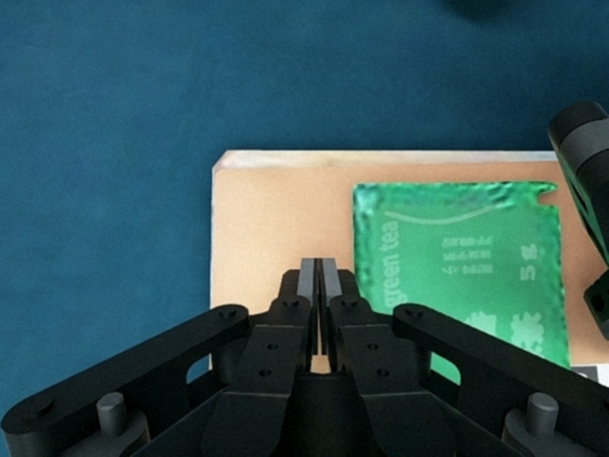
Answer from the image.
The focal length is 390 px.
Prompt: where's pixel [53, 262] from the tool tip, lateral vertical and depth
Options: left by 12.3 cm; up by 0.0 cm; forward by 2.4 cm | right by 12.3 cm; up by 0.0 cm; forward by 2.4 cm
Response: left by 12.3 cm; up by 0.0 cm; forward by 2.4 cm

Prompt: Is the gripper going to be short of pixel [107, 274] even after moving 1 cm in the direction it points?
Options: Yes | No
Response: Yes

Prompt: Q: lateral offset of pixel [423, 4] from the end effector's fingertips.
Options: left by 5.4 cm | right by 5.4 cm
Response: right by 5.4 cm

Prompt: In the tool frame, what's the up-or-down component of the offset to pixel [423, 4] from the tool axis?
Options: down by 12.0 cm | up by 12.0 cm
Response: up by 12.0 cm

